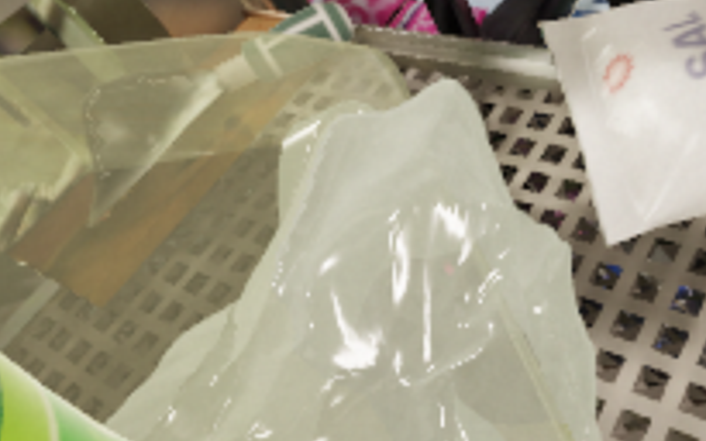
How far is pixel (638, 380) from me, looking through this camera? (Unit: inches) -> Approximately 11.9 in.
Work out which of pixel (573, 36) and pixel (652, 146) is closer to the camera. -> Pixel (652, 146).
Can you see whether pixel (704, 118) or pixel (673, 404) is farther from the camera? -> Pixel (673, 404) is more distant.
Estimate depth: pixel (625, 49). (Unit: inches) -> That's 8.6 in.
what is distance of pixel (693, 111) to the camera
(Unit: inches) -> 7.3 in, roughly.
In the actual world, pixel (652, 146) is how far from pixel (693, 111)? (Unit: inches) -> ~0.6 in
